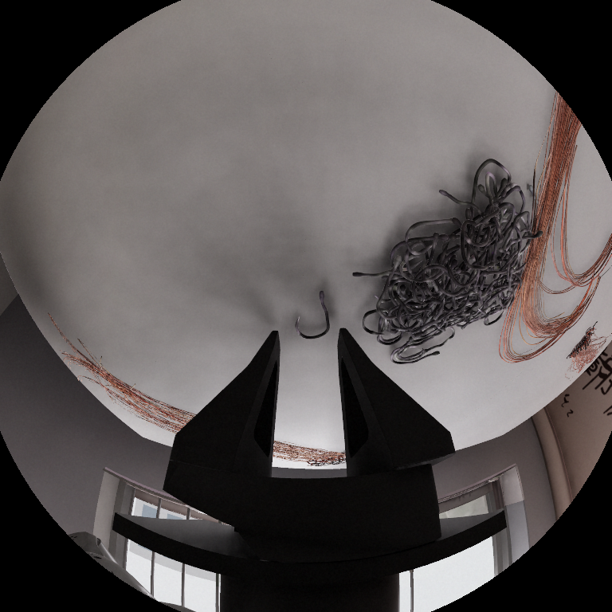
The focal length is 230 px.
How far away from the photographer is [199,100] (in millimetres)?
52

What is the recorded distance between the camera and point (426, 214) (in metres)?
0.083

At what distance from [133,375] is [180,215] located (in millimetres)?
192

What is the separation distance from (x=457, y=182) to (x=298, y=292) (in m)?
0.091

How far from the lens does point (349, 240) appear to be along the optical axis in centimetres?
9.3

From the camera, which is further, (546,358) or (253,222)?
(546,358)

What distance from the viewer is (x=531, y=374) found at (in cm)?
20.0

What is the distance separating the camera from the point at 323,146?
6.8cm

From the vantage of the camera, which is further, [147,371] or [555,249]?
[147,371]

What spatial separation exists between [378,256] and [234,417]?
8.6 cm

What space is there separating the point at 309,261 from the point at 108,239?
0.110 meters

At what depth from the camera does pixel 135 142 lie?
58mm

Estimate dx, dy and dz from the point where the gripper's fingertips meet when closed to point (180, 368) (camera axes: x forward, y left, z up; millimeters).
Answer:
(42, 104, -34)

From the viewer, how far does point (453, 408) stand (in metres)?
0.231

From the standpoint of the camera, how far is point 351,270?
0.337 feet

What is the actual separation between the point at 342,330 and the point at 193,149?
0.341 ft

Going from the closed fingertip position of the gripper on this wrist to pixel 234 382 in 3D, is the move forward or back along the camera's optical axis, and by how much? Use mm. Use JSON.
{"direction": "back", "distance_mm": 46}

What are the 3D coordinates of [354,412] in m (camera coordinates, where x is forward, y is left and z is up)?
(0.096, -0.022, -0.049)

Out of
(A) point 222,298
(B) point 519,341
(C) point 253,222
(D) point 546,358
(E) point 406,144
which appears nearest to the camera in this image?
(E) point 406,144

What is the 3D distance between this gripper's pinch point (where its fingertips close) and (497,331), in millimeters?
150

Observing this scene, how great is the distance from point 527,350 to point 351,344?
0.745ft

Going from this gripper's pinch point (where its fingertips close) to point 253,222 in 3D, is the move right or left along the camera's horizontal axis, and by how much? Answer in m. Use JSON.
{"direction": "left", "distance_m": 0.023}

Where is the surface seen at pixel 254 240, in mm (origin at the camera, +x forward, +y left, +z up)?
(93, 22, 28)

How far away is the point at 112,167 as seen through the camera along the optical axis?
6.3cm

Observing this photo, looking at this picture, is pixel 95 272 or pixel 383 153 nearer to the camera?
pixel 383 153

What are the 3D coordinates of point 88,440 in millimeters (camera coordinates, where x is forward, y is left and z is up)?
(497, 876, -541)

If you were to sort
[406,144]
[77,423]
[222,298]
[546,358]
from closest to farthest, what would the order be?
1. [406,144]
2. [222,298]
3. [546,358]
4. [77,423]
